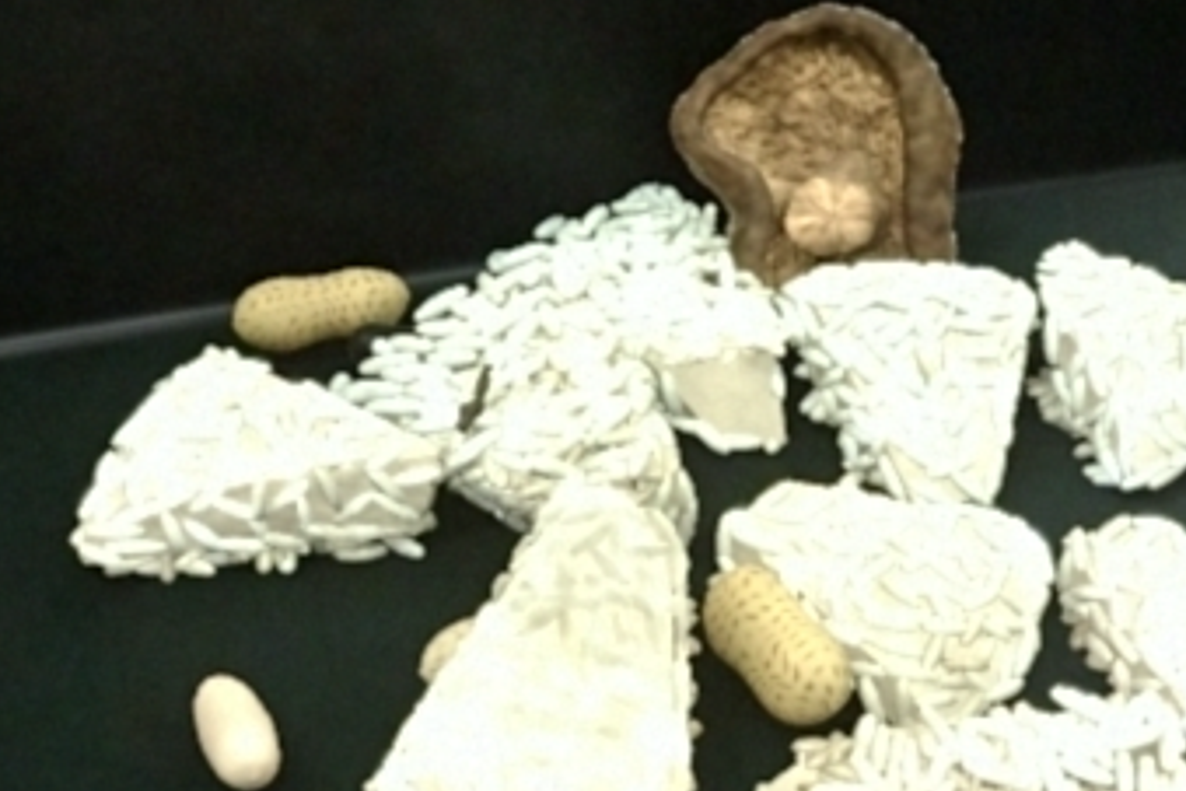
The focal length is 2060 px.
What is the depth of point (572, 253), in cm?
23.9
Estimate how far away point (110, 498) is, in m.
0.209
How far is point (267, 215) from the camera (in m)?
0.237
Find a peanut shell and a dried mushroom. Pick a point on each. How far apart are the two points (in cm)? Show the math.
Peanut shell: at (369, 295), depth ≈ 23.4 cm
Dried mushroom: at (788, 117), depth ≈ 24.3 cm
Offset across the image ≈ 5.3 cm
Depth offset = 24.3 - 23.4 = 0.9 cm
Total distance = √(offset across the image² + depth offset²) = √(5.3² + 0.9²) = 5.4 cm
